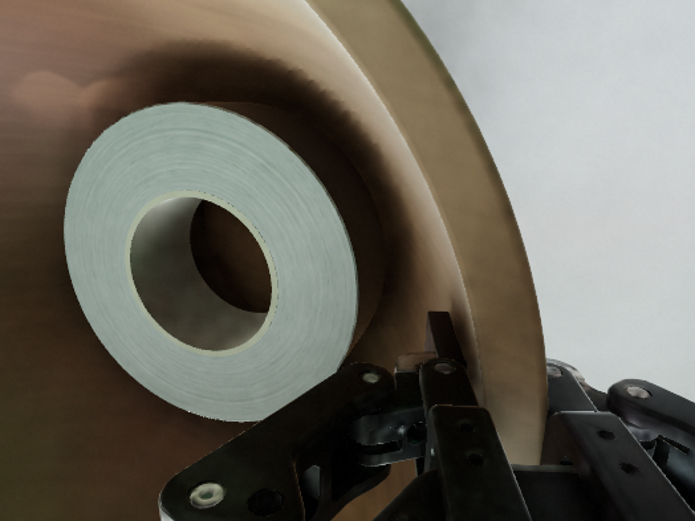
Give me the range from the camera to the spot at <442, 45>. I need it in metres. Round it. Roughly 0.25 m.
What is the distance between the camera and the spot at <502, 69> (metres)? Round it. Maybe 0.24 m.
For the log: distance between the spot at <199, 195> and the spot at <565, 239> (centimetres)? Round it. Roughly 18 cm in a straight line.
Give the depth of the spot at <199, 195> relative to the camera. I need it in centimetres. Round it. It's roughly 22 cm from the lens.
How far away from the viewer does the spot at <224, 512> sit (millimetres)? I'd estimate 78 mm.
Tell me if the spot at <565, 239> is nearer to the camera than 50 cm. yes
